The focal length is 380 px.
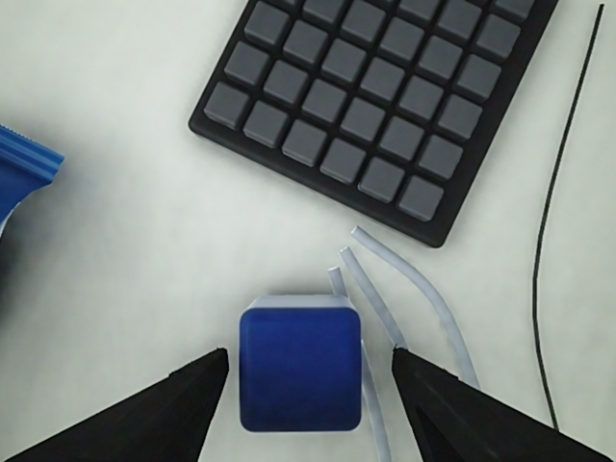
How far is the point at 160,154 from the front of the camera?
181 mm

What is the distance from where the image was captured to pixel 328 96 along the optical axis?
0.156 metres

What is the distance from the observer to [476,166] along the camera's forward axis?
163 millimetres

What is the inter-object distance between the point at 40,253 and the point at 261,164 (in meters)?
0.114

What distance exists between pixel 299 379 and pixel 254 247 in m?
0.067

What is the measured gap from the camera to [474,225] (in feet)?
0.587

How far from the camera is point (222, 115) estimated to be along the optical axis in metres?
0.156

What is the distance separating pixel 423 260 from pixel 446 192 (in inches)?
1.38

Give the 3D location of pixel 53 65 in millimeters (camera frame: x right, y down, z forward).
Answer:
(-122, -79, 182)

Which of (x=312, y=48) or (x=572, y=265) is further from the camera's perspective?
(x=572, y=265)

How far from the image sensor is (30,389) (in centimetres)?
17.8

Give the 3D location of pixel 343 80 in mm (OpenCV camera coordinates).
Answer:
(15, -63, 158)

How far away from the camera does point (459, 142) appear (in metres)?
0.163

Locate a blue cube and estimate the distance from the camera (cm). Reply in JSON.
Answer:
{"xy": [298, 342], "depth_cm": 13.6}

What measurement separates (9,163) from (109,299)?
0.070m

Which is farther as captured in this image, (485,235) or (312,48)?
(485,235)

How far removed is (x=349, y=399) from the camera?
0.443ft

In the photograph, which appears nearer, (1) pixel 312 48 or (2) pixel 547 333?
(1) pixel 312 48
